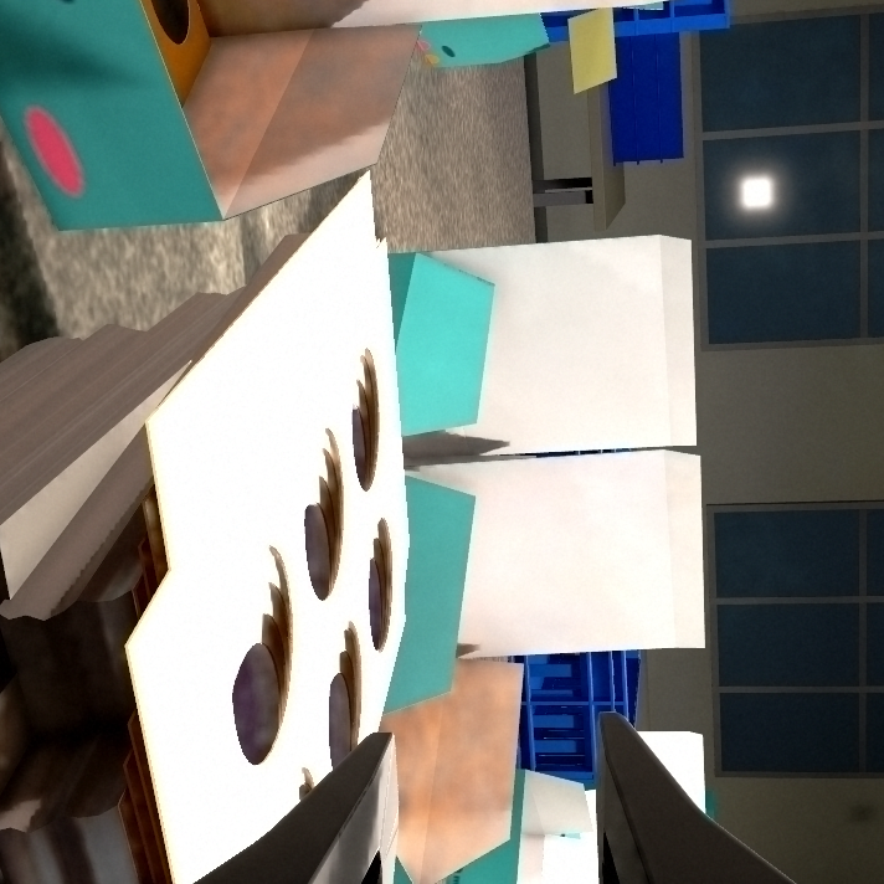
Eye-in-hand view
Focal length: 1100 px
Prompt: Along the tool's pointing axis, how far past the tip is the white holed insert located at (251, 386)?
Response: 8.5 centimeters

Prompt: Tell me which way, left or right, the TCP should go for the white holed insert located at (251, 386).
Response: Left

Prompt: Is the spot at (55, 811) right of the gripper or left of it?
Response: Left

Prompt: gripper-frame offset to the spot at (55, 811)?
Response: 7.1 centimeters to the left, 2.8 centimeters down and 2.2 centimeters forward

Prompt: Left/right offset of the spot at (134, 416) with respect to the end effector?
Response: 7.9 centimeters to the left

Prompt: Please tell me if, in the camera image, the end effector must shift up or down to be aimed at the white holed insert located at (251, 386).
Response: Up

